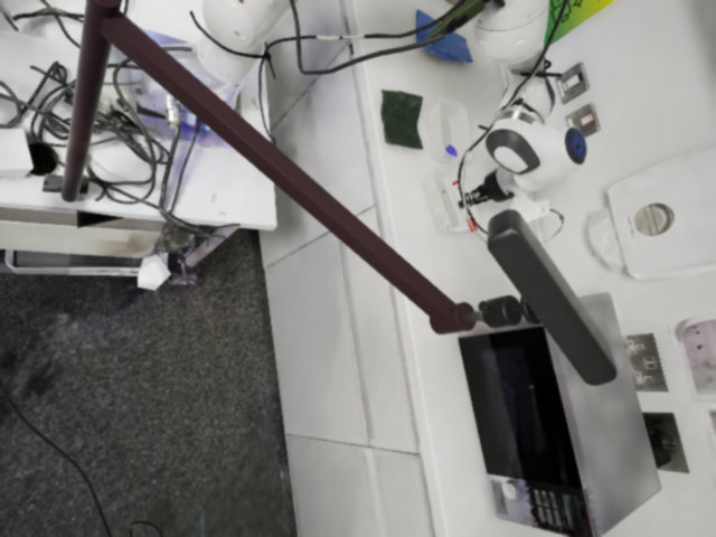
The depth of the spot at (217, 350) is 170 cm.
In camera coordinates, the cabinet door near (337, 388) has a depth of 134 cm.
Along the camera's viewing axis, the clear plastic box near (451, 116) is 130 cm out.
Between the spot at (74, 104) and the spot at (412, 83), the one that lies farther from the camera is the spot at (412, 83).
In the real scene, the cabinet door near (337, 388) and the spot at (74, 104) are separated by 99 cm, point to point.
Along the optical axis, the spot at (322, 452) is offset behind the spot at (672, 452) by 29 cm.
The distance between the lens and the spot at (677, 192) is 100 cm.
